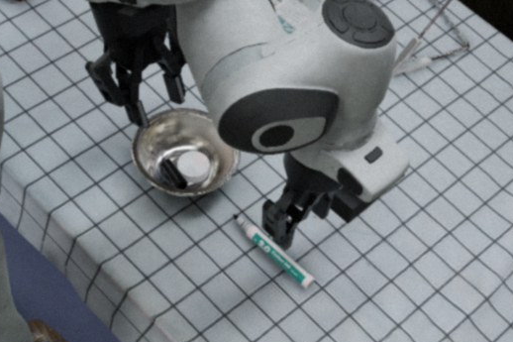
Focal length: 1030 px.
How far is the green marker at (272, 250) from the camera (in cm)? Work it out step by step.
Physical size ≈ 13.5 cm
Opposite edges: (233, 214), (311, 285)
Size in the image = √((311 - 233)² + (285 - 214)²) = 105 px
Distance = focal length × physical size / size in the image = 1030 × 13.5 / 105 = 132.4 cm
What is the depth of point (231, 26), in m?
0.921
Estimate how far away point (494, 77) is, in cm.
150.5
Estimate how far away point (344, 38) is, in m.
0.890
